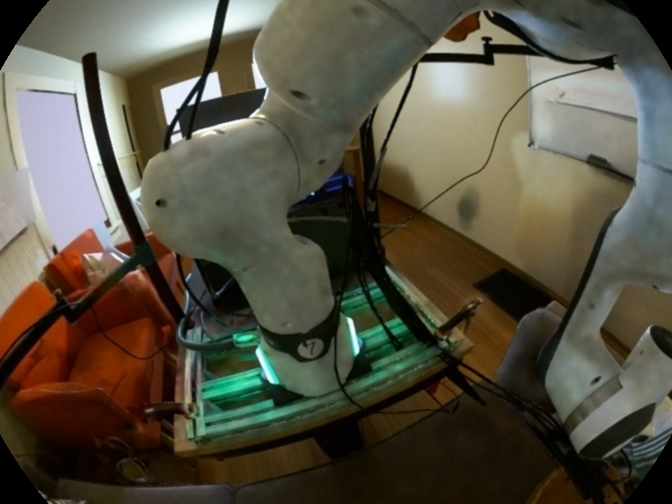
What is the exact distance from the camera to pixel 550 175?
1.19 m

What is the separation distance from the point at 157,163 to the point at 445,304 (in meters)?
1.70

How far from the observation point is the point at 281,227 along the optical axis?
0.23 metres

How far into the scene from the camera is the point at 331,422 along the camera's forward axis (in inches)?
15.60

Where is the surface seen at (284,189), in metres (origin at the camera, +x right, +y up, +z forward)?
(-0.046, 0.056, 0.227)

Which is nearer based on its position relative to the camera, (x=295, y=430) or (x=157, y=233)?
(x=157, y=233)

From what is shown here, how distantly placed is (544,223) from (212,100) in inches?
72.87

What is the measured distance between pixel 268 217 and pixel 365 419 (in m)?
1.14

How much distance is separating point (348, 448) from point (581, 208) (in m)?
1.65

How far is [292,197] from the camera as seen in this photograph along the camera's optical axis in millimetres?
246

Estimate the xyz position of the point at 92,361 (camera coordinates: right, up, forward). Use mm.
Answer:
(-1129, -510, 771)

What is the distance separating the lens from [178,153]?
0.16 metres

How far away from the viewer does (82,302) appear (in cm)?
32.2

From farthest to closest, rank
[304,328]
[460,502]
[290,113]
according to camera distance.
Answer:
1. [460,502]
2. [304,328]
3. [290,113]

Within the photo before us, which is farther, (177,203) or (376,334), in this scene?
(376,334)

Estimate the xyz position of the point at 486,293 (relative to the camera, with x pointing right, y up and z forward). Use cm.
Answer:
(103.1, -28.2, 158.3)

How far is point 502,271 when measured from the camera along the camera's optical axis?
173.9cm

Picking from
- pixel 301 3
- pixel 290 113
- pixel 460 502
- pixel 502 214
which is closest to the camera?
pixel 301 3

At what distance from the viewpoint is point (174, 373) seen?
1.32 m

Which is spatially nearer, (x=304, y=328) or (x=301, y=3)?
(x=301, y=3)

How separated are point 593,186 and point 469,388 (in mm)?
1384

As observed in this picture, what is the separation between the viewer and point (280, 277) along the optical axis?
0.863ft

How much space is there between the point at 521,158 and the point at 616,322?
1.22 m
